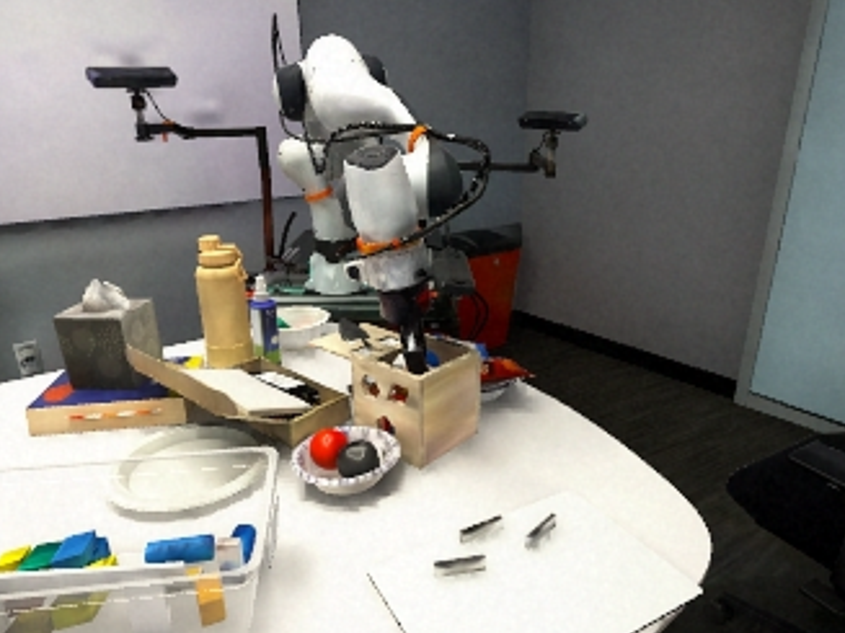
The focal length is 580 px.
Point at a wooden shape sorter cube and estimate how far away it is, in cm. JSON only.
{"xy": [448, 391], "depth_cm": 84.1}
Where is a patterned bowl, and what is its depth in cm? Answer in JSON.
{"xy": [303, 463], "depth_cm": 80.7}
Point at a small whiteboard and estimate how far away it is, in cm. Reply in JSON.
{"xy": [538, 587], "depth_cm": 61.9}
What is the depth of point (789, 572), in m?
1.687
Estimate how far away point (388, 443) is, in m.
0.837
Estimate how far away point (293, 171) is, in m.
1.399
